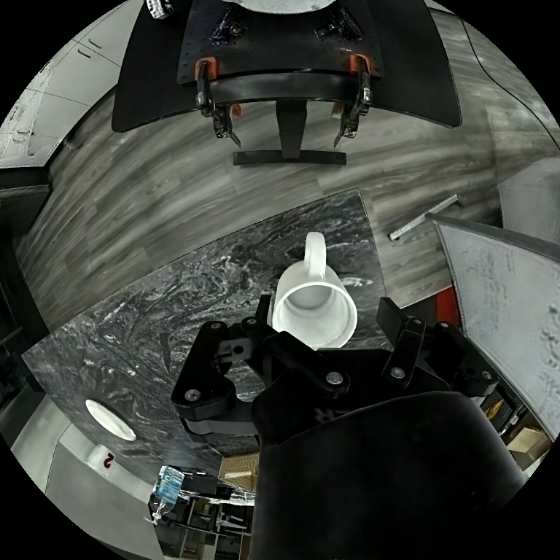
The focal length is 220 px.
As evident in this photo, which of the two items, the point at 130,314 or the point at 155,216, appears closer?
the point at 130,314

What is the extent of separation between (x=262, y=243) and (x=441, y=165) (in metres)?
1.508

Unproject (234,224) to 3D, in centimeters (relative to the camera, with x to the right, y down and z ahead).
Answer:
(-27.0, -32.6, 125.3)

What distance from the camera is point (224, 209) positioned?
1224 mm

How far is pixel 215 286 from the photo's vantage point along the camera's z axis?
1.085 feet

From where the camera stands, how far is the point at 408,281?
133.0 centimetres

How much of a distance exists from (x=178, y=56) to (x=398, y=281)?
60.60 inches

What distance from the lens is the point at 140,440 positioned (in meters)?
0.565

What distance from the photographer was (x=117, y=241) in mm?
1302

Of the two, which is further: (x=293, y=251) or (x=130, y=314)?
(x=130, y=314)

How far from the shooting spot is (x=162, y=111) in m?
0.232

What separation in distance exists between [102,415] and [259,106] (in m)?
1.701

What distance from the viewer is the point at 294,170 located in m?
1.135

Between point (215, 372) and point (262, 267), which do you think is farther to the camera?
point (262, 267)

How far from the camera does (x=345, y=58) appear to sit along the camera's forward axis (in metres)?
0.185

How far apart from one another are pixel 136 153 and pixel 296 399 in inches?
65.87

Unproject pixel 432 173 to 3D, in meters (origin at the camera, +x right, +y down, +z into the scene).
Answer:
(0.999, -0.694, 1.076)
